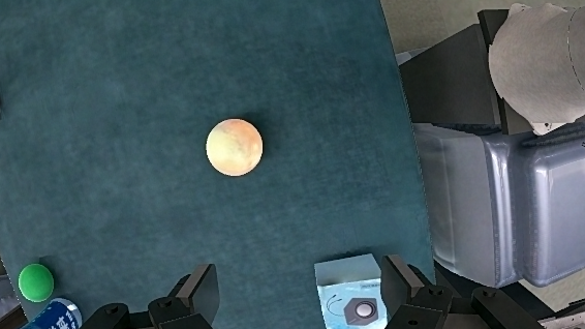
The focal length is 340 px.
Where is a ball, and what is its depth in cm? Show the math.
Position in the image: (235, 157)
Edges: (206, 147), (262, 147)
Size in the image = 262 - 206 = 56 px
True size: about 6.1 cm
Distance = focal length * true size / size in the image = 340 * 6.1 / 56 = 37.0 cm
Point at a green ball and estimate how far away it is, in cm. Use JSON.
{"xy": [31, 282], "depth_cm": 40.7}
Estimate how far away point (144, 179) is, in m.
0.419
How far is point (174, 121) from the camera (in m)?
0.400
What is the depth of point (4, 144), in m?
0.411
